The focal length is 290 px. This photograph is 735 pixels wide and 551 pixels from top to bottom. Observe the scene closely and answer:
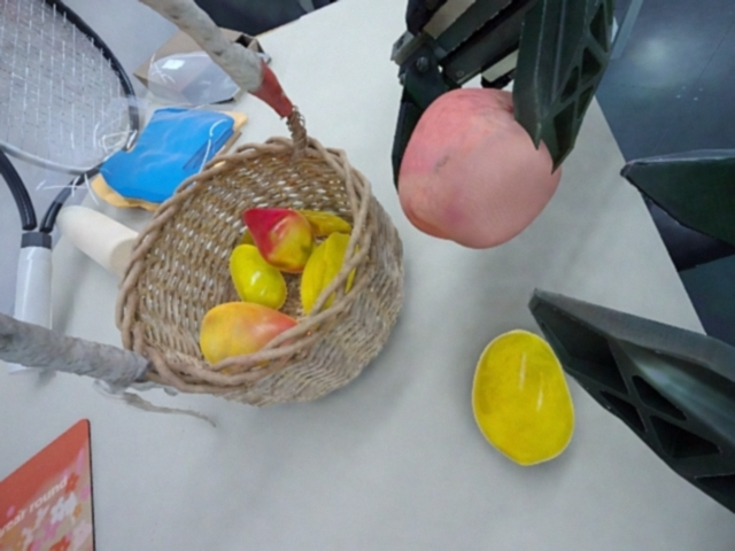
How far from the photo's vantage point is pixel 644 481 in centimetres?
16.4

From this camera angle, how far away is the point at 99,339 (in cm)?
36.2

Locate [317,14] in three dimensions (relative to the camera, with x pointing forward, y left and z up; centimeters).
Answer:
(56.6, 9.7, 51.0)

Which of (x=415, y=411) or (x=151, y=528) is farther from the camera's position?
(x=151, y=528)

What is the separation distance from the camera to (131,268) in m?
0.222

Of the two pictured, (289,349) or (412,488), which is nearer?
(289,349)

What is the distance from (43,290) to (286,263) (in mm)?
373

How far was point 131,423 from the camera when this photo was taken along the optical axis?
292 millimetres

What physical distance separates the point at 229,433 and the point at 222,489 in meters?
0.040

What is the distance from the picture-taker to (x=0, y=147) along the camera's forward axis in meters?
0.397

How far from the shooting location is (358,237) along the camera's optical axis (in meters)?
0.172

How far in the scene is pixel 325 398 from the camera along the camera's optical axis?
241mm

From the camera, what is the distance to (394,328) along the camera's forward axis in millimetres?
248

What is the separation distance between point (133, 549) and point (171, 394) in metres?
0.168

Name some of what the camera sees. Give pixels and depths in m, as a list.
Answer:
- beige wooden rolling pin (89, 225): 0.378 m
- pink peach (459, 200): 0.090 m
- yellow fruit (517, 390): 0.156 m
- wicker basket (299, 369): 0.171 m

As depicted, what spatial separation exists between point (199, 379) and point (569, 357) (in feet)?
0.572

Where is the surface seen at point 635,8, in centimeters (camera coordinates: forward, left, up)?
(110.6, -102.1, 101.7)

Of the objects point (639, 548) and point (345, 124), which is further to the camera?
point (345, 124)
